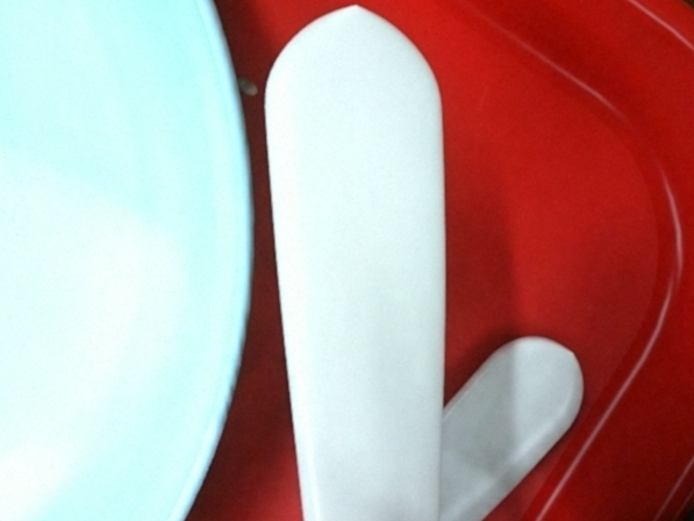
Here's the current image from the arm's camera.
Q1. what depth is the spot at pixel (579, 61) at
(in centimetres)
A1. 13.1 centimetres.

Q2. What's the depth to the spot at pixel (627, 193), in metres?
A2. 0.138 metres.

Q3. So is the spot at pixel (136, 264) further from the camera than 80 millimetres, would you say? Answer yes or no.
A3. Yes.

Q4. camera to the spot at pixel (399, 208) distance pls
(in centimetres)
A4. 8.5 centimetres.

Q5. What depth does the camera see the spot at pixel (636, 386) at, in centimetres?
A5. 14.0 centimetres.

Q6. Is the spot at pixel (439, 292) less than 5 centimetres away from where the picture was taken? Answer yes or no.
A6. No.

